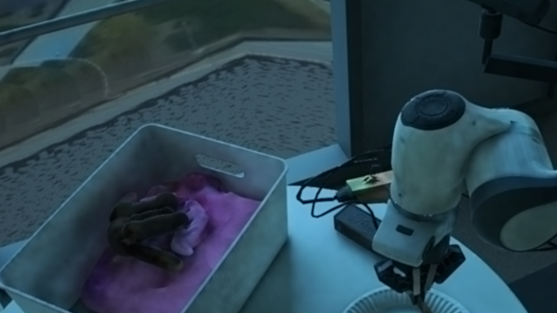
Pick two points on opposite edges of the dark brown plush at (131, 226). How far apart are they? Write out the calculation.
Actual span ≈ 10.4 cm
Opposite edges: (109, 223), (173, 232)
Span in pixels = √((173 − 109)² + (232 − 223)²) = 65 px
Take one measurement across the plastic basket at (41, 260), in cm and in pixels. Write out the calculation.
Actual span ≈ 32.0 cm
Opposite edges: (76, 190), (244, 302)
Span in pixels = √((244 − 76)² + (302 − 190)²) = 202 px
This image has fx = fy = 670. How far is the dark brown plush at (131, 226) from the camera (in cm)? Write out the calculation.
Distance from the camera = focal length × actual span ÷ span in pixels = 670 × 10.4 ÷ 65 = 107.2 cm
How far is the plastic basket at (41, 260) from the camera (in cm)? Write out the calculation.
Distance from the camera = focal length × actual span ÷ span in pixels = 670 × 32.0 ÷ 202 = 106.1 cm
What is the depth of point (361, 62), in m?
2.482
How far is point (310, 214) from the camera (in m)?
1.211
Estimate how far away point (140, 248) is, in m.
1.025
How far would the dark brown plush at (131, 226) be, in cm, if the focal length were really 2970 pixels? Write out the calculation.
Distance from the camera = focal length × actual span ÷ span in pixels = 2970 × 10.4 ÷ 65 = 475.2 cm
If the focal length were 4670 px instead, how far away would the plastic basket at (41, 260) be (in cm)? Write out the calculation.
Distance from the camera = focal length × actual span ÷ span in pixels = 4670 × 32.0 ÷ 202 = 739.8 cm
